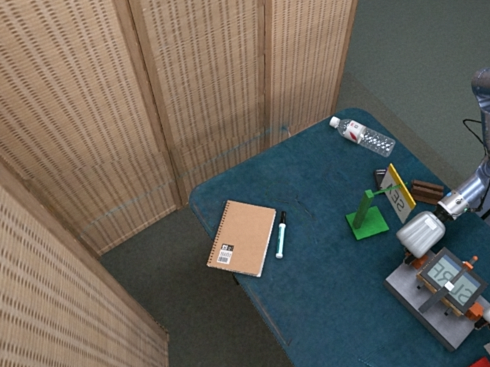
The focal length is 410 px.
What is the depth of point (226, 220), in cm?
119.8
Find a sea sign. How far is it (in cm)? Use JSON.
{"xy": [401, 206], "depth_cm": 109.8}
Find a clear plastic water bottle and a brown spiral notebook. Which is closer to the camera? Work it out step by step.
Clear plastic water bottle: pixel (379, 146), depth ≈ 131.9 cm
Brown spiral notebook: pixel (234, 252), depth ≈ 114.0 cm
Depths: 114.0 < 131.9
Answer: brown spiral notebook
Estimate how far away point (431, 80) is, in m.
2.64
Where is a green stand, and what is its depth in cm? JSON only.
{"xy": [361, 223], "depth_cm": 116.3}
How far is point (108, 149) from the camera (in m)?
1.46
